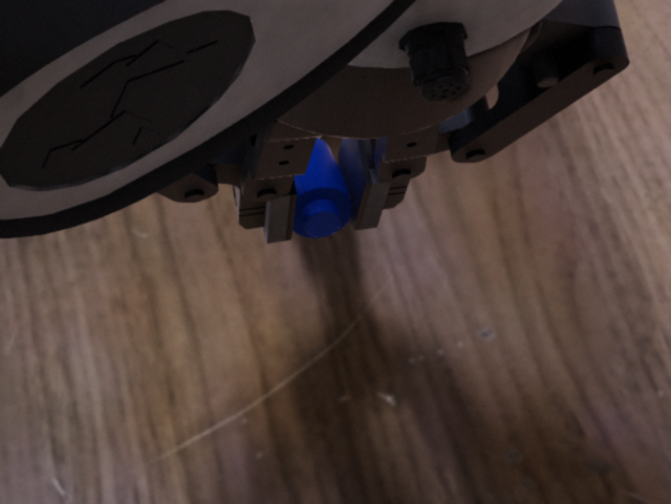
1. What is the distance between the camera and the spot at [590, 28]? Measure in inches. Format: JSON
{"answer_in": 16.0}
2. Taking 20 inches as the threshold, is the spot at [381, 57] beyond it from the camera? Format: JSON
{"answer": false}
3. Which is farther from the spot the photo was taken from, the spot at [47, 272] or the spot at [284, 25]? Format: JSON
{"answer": "spot at [47, 272]"}
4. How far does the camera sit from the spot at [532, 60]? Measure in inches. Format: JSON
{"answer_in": 16.3}
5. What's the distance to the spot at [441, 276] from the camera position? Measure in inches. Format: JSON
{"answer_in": 21.7}
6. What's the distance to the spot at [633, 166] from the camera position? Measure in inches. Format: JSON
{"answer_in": 23.0}
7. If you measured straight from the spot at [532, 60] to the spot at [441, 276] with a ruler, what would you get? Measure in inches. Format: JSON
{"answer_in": 5.7}
